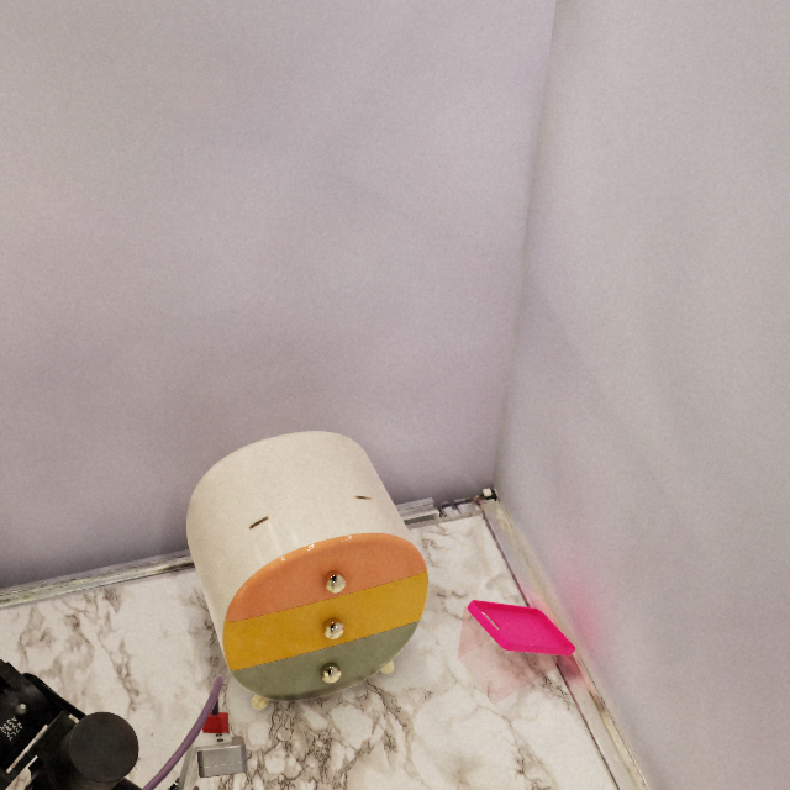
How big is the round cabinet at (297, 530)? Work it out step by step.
True span ~ 29.9 cm
Endpoints: (267, 438), (350, 687)
Span in pixels = sqrt((350 - 267)**2 + (687 - 438)**2) = 262 px
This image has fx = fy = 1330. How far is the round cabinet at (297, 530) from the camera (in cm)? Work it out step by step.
Distance from the camera = focal length * true span / span in pixels = 1330 * 29.9 / 262 = 151.8 cm
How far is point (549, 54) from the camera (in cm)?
141.2
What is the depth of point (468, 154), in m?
1.46
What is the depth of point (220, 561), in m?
1.39
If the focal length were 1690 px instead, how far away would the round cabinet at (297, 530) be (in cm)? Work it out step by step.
Distance from the camera = focal length * true span / span in pixels = 1690 * 29.9 / 262 = 192.9 cm
